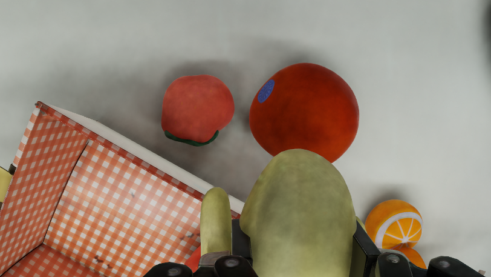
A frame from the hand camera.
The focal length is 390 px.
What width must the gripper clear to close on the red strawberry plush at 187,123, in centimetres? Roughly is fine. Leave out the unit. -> 6
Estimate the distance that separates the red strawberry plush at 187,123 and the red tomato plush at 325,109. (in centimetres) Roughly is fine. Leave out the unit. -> 10
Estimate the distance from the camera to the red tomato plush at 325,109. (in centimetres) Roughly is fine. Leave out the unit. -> 25
